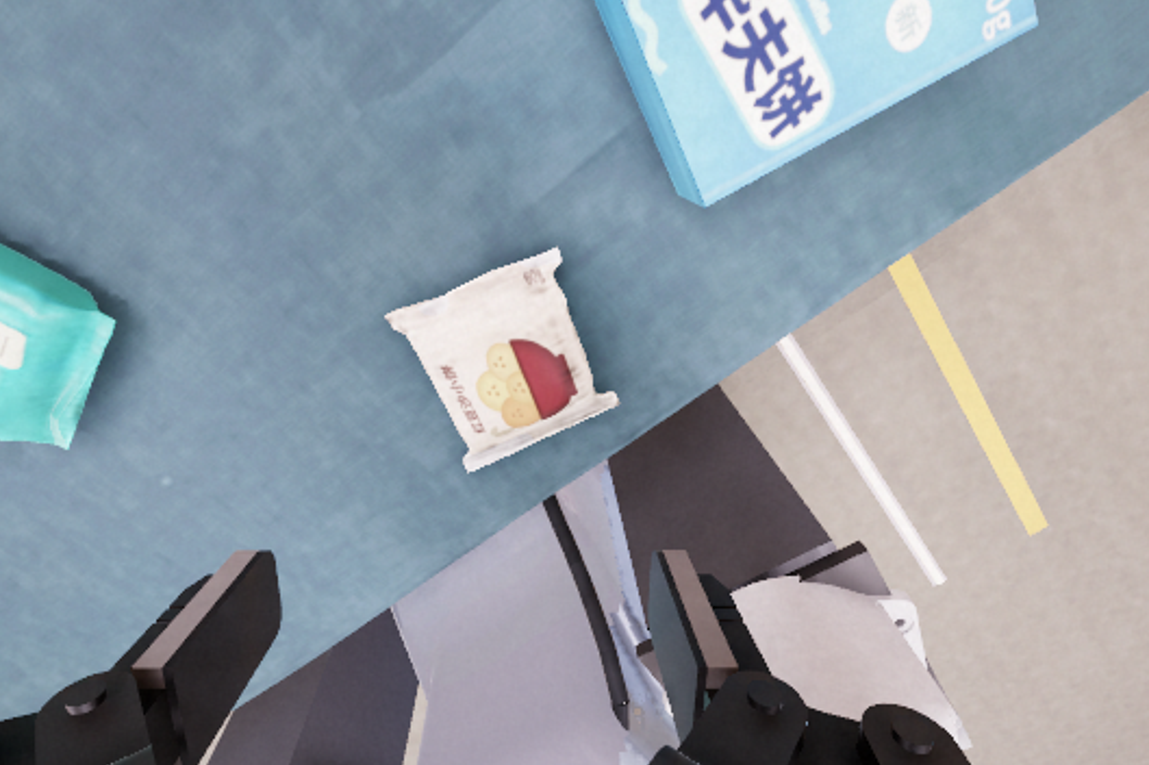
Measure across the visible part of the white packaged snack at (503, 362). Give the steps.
Actual size ~ 9.9 cm
Opposite edges: (470, 280), (536, 440)
Size in pixels = sqrt((536 - 470)**2 + (440 - 280)**2) = 173 px
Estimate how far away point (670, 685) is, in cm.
11.2
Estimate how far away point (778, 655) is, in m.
0.348
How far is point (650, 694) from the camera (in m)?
0.515
